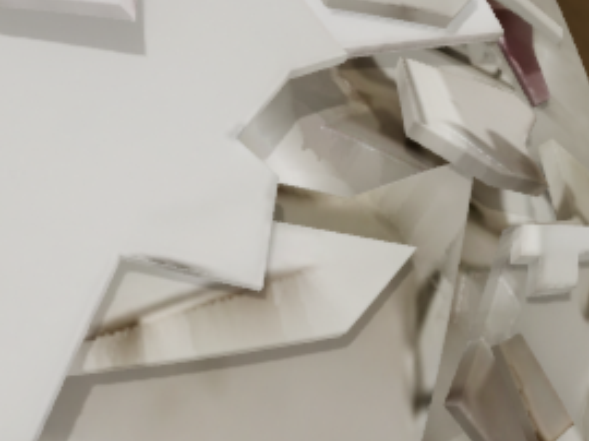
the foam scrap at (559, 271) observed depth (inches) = 8.3
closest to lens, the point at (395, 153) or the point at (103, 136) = point at (103, 136)
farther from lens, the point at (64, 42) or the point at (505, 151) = point at (505, 151)
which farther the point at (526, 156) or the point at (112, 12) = point at (526, 156)
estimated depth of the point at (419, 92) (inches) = 9.3
